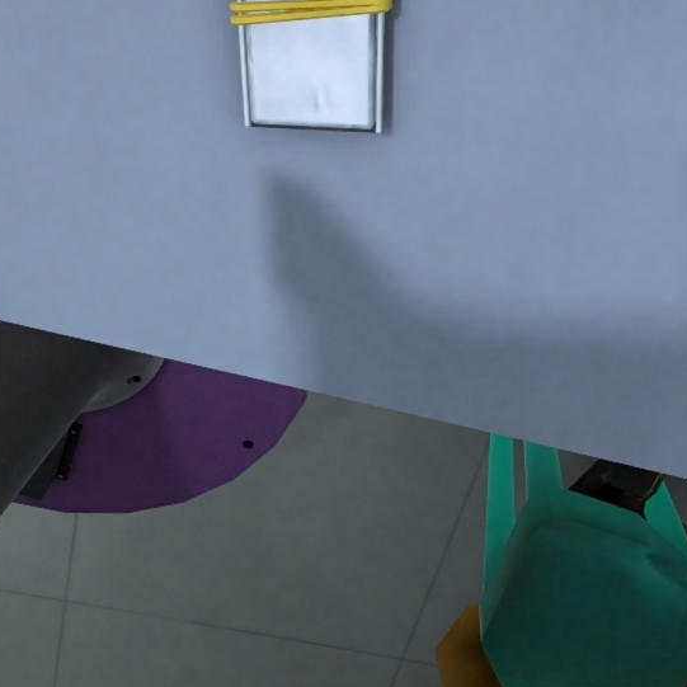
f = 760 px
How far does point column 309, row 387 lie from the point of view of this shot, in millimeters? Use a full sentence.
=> In this image, the depth of point column 309, row 387 is roughly 162 mm.
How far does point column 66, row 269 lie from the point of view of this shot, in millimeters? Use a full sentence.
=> In this image, the depth of point column 66, row 269 is roughly 153 mm.
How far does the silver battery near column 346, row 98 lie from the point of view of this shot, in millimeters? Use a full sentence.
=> In this image, the depth of the silver battery near column 346, row 98 is roughly 125 mm.
